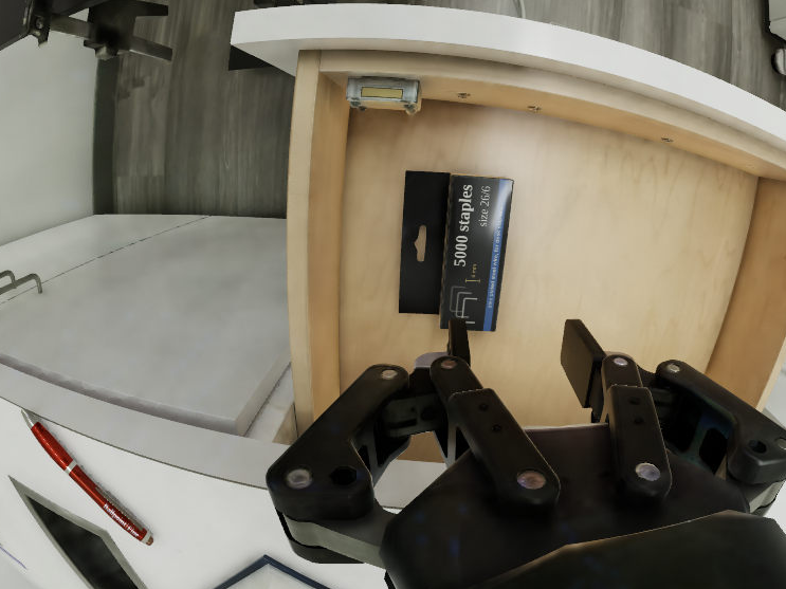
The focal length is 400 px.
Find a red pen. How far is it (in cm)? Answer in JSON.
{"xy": [126, 525], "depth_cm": 18.5}
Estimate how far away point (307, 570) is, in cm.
20.7
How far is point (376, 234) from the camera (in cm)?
29.1
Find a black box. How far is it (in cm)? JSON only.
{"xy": [469, 287], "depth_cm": 27.6}
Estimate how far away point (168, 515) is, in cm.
19.2
